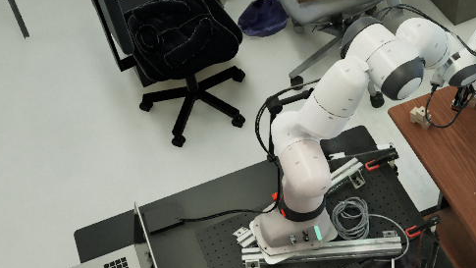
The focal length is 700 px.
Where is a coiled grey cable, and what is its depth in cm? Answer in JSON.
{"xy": [347, 203], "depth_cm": 209.6}
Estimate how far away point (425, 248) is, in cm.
202.6
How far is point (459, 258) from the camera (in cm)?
271.8
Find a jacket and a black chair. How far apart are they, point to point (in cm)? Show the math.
Jacket: at (180, 47), depth ≈ 283.8 cm
Black chair: at (109, 17), depth ≈ 262.6 cm
Gap in the image plane ≈ 25.2 cm
Depth gap = 283.8 - 262.6 = 21.2 cm
Total distance = √(gap in the image plane² + depth gap²) = √(25.2² + 21.2²) = 32.9 cm
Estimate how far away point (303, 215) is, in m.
1.899
